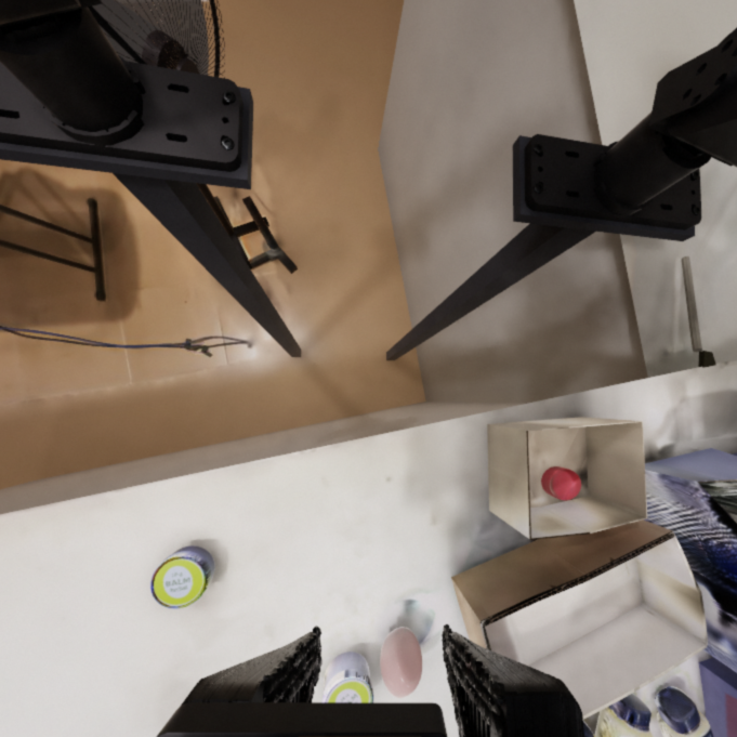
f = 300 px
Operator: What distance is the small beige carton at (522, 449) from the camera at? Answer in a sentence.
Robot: The camera is separated from the small beige carton at (522, 449) by 228 millimeters.
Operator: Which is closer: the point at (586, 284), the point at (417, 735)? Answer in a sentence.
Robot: Of the point at (417, 735) and the point at (586, 284), the one nearer the lens is the point at (417, 735).
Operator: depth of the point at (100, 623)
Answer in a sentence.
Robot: Measured from the camera, the point at (100, 623) is 236 millimeters away.
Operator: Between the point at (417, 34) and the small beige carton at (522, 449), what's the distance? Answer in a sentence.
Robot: The estimated distance from the small beige carton at (522, 449) to the point at (417, 34) is 1357 millimeters.
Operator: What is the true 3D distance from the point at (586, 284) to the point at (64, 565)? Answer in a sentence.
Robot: A string stretched from the point at (586, 284) to the point at (64, 565) would measure 735 millimeters.
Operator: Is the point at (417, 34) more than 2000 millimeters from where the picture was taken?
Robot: No.
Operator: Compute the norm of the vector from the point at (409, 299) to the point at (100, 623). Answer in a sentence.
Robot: As the crow flies, the point at (409, 299) to the point at (100, 623) is 1480 millimeters.
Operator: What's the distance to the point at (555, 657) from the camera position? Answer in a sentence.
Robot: Seen from the camera, the point at (555, 657) lies at a depth of 258 millimeters.
